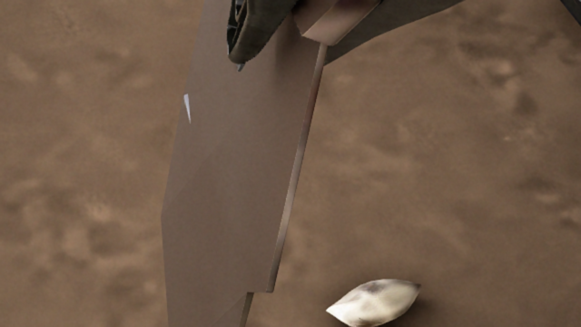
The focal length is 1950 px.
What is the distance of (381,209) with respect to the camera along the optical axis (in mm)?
742

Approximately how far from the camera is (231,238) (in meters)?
0.533

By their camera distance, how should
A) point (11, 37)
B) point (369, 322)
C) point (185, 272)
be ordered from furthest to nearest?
1. point (11, 37)
2. point (369, 322)
3. point (185, 272)

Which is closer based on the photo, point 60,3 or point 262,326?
point 262,326

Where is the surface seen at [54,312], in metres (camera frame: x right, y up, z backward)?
(-0.086, -0.055, -0.712)

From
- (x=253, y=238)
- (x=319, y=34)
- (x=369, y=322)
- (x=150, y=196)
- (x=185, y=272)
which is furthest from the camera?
(x=150, y=196)

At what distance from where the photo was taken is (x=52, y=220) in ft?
2.444

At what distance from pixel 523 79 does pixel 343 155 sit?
84 millimetres

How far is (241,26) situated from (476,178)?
27.6cm

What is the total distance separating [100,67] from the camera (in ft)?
2.638

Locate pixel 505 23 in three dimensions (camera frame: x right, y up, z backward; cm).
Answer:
(9.0, 5.9, -81.3)

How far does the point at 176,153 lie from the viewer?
2.086ft

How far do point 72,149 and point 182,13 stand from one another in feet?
0.294

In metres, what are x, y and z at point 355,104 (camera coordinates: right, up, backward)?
(0.026, 0.024, -0.783)

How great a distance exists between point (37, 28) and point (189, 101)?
8.41 inches

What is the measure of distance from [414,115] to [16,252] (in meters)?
0.167

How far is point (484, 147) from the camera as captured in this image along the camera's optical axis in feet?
2.502

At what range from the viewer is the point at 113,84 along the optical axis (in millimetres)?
796

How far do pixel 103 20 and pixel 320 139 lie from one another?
0.118 metres

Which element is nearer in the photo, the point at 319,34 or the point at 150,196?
the point at 319,34

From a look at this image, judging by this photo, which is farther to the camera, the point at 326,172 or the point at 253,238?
the point at 326,172

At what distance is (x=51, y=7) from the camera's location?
832 millimetres

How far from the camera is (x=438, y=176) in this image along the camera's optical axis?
2.469 ft
